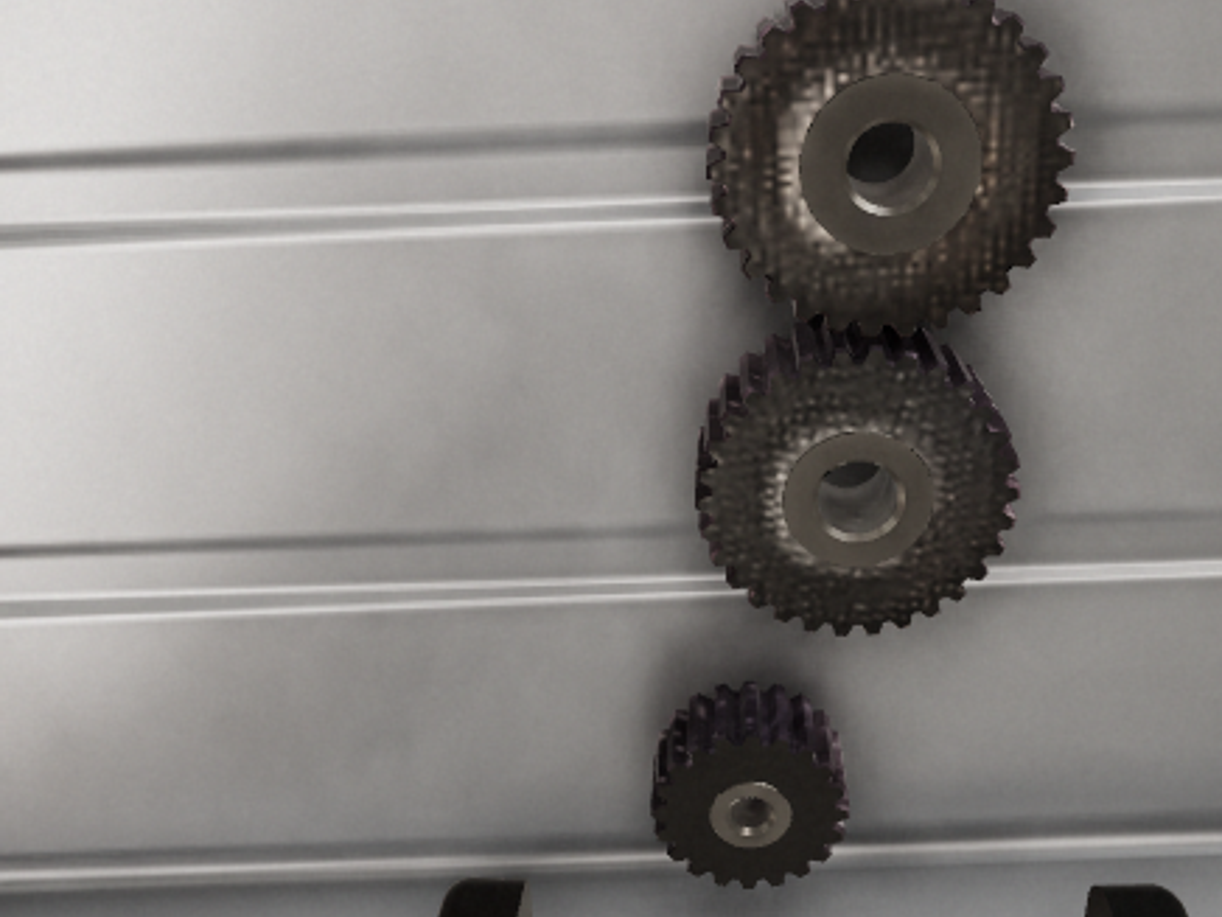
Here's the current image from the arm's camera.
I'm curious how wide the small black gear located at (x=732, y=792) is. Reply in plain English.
Probably around 2.1 centimetres.
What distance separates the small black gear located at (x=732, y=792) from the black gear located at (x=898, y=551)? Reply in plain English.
Just about 3.5 centimetres.
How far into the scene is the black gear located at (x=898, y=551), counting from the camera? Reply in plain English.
It's about 11.4 centimetres away.
